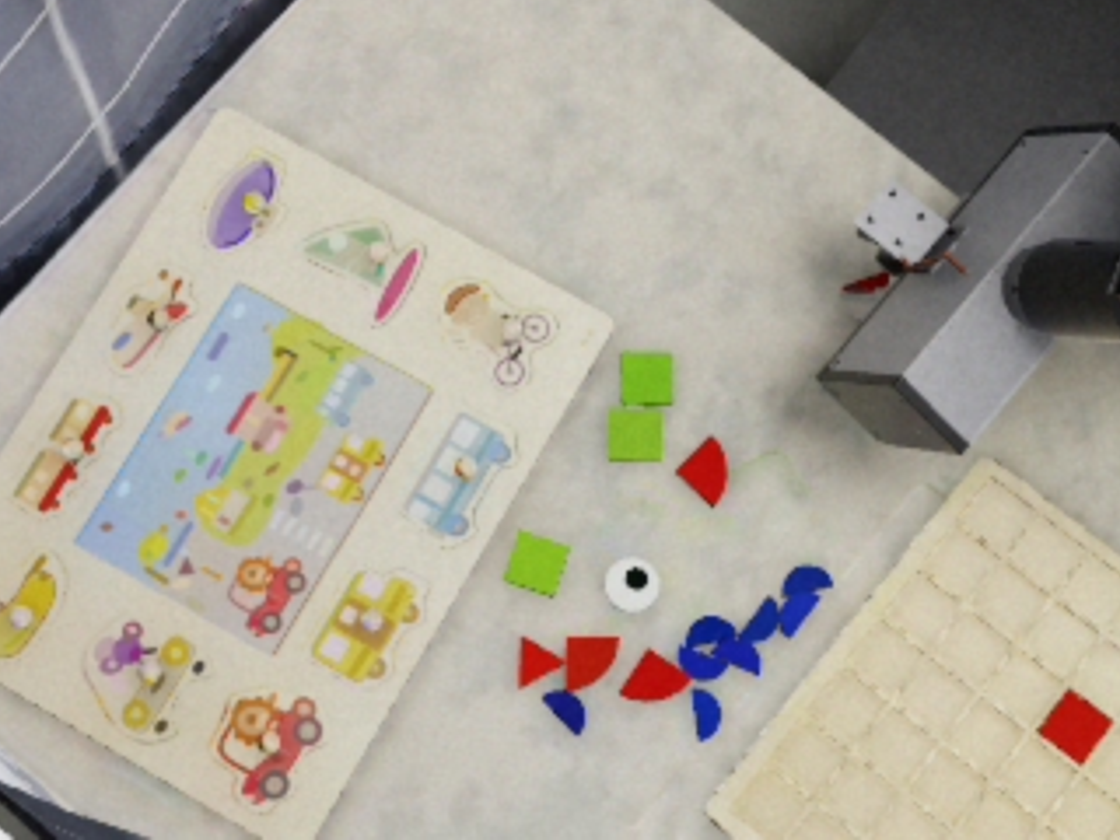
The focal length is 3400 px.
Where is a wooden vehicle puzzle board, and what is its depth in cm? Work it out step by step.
Position in the image: (243, 460)
Endpoints: (98, 741), (412, 209)
Span in the image = √((412 - 98)² + (741 - 209)²) = 618 px
Real span ≈ 29.2 cm
Distance = focal length × real span / span in the image = 3400 × 29.2 / 618 = 160.6 cm
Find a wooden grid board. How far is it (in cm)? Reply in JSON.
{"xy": [978, 572], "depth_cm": 158.9}
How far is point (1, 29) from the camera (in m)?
1.421
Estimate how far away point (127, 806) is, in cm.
155.6
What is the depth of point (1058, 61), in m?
2.062
